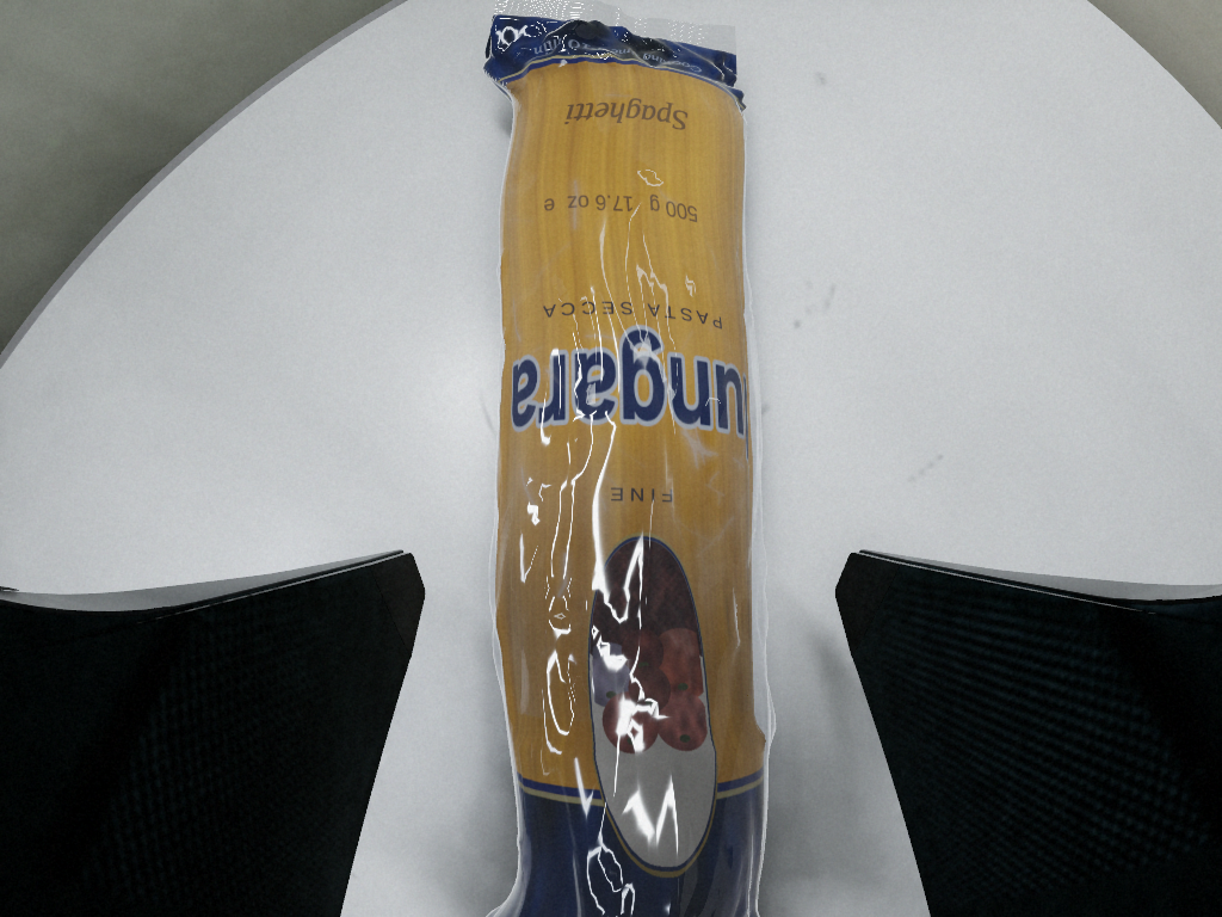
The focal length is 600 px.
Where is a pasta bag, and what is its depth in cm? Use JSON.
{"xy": [652, 755], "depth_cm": 9.6}
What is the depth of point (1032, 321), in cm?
15.8
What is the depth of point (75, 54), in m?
0.136
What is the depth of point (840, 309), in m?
0.158
